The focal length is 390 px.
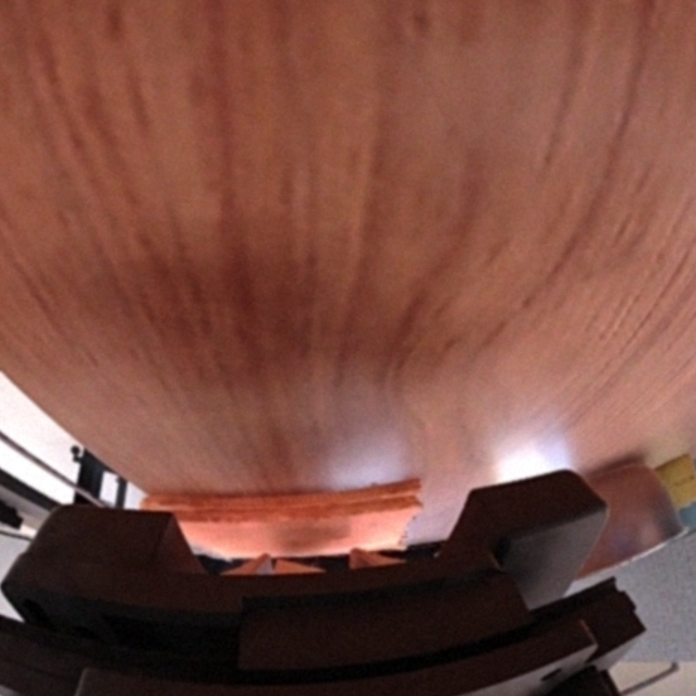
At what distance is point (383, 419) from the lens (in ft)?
0.28

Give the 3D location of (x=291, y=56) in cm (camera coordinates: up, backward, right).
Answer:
(2.5, -2.7, -0.4)

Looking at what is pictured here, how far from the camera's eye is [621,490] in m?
0.15

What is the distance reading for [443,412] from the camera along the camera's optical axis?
84 mm

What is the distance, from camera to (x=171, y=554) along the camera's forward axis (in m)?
0.04

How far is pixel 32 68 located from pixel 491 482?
168 millimetres

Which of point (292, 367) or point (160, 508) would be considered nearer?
point (292, 367)

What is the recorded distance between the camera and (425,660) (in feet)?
0.10

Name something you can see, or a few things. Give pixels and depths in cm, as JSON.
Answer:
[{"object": "orange cloth", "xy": [271, 527], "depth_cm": 12.6}]

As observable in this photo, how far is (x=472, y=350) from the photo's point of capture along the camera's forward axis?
0.07 m

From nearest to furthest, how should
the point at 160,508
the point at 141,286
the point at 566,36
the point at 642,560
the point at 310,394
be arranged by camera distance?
the point at 566,36 < the point at 141,286 < the point at 310,394 < the point at 160,508 < the point at 642,560

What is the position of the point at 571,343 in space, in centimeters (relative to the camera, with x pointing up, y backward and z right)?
(0.1, -6.9, 4.4)

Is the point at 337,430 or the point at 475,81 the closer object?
the point at 475,81

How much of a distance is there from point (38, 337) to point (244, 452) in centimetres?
5.6

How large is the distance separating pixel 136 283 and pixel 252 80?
3.0 cm

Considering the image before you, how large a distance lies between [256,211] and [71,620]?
0.05 meters

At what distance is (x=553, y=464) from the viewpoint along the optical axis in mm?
137

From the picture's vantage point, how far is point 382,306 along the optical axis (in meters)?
0.06
